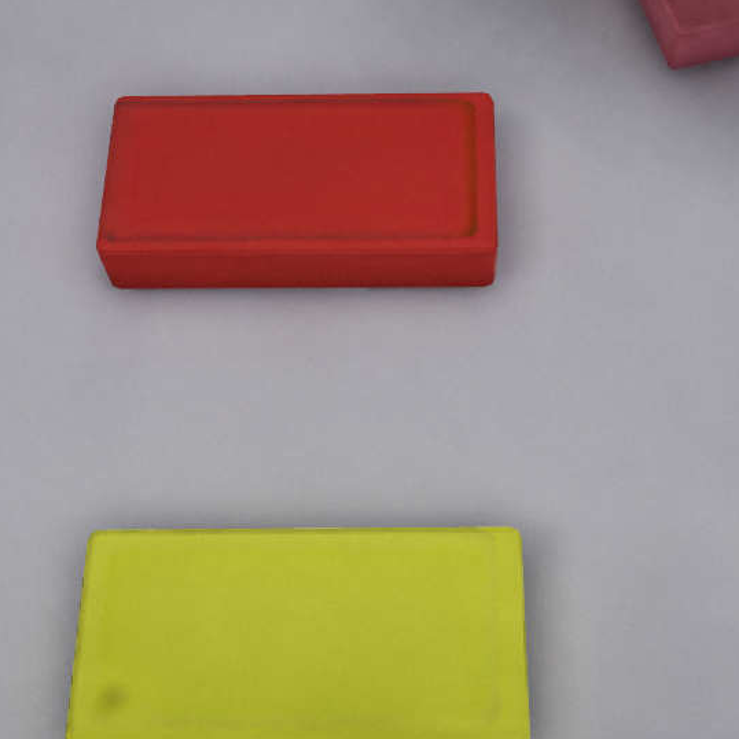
- farther target (the yellow block at pixel (x=383, y=624), the red block at pixel (x=346, y=153)): red block
- the spot at (x=378, y=714) distance from viewpoint (inches): 6.3
- line length the red block at pixel (x=346, y=153) to the spot at (x=445, y=451) (inches): 2.0
- the spot at (x=346, y=342) depth (inches): 7.9
- the spot at (x=421, y=506)–the yellow block at pixel (x=383, y=624) distance (inches): 1.0
